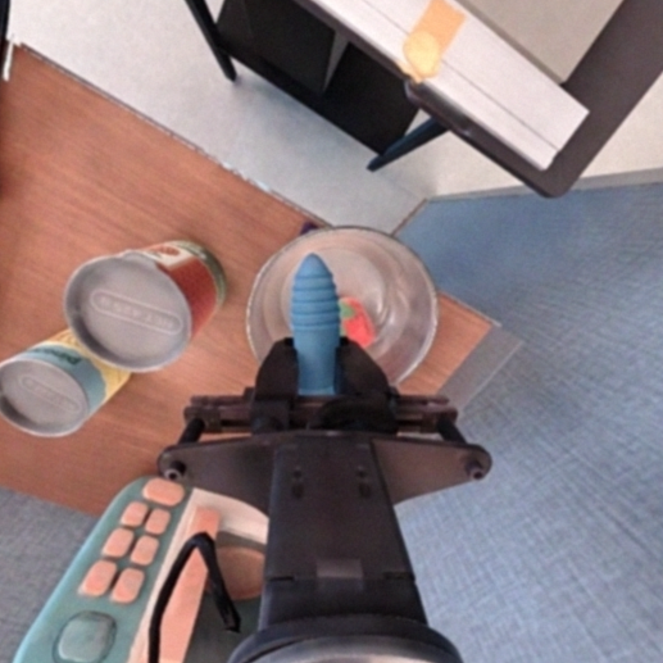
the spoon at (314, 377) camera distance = 133 mm
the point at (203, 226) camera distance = 191 mm
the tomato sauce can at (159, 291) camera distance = 136 mm
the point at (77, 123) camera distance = 153 mm
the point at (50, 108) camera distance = 148 mm
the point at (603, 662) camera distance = 192 mm
